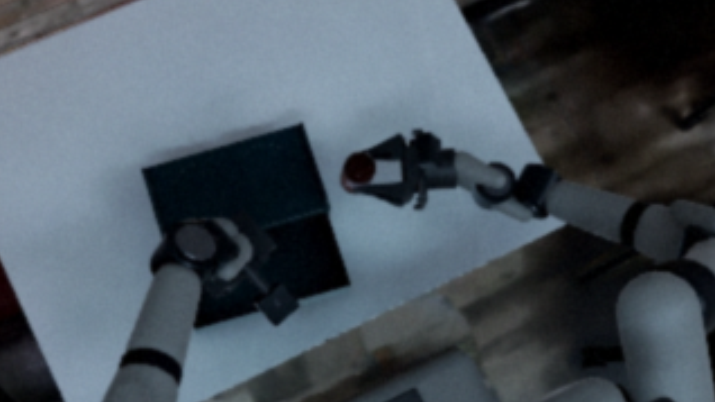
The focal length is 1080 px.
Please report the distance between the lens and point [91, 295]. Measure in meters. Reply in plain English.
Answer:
The depth is 1.58 m.
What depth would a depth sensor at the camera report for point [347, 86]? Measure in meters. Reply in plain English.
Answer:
1.71 m, roughly.
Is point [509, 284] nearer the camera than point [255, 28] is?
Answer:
no
